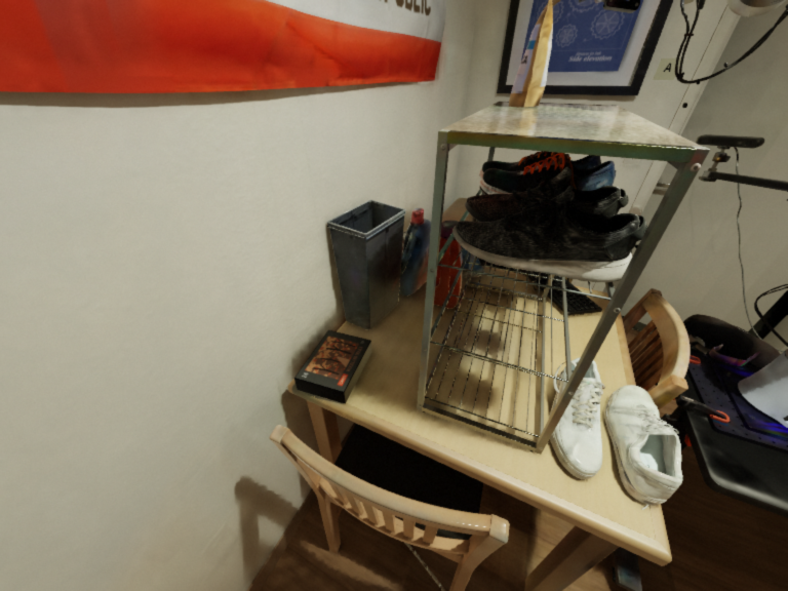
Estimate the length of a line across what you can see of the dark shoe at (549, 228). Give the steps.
Actual size ≈ 13.0 cm
Opposite edges: (541, 272), (556, 195)
Apparent size = sqrt((556 - 541)^2 + (272 - 195)^2) = 78 px
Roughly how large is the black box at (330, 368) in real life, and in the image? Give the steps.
Actual size ≈ 20.1 cm
Opposite edges: (317, 395), (348, 334)
Apparent size = sqrt((348 - 317)^2 + (395 - 334)^2) = 68 px
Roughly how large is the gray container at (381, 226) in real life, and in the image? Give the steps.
Actual size ≈ 41.2 cm
Opposite edges: (357, 326), (368, 201)
Apparent size = sqrt((368 - 357)^2 + (326 - 201)^2) = 125 px
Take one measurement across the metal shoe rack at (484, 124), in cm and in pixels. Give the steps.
Actual size ≈ 31.8 cm
Opposite edges: (432, 206), (620, 310)
Apparent size = sqrt((620 - 432)^2 + (310 - 206)^2) = 215 px
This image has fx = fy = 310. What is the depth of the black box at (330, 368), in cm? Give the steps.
Distance = focal length * actual size / apparent size = 310 * 20.1 / 68 = 91.6 cm
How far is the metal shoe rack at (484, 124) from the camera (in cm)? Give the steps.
Distance = focal length * actual size / apparent size = 310 * 31.8 / 215 = 45.9 cm
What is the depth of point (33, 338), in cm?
38.5
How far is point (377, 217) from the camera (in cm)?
101.7
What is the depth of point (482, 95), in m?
1.660
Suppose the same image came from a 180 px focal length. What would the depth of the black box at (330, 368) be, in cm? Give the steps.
Distance = focal length * actual size / apparent size = 180 * 20.1 / 68 = 53.2 cm
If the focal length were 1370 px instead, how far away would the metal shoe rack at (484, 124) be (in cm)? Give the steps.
Distance = focal length * actual size / apparent size = 1370 * 31.8 / 215 = 202.6 cm
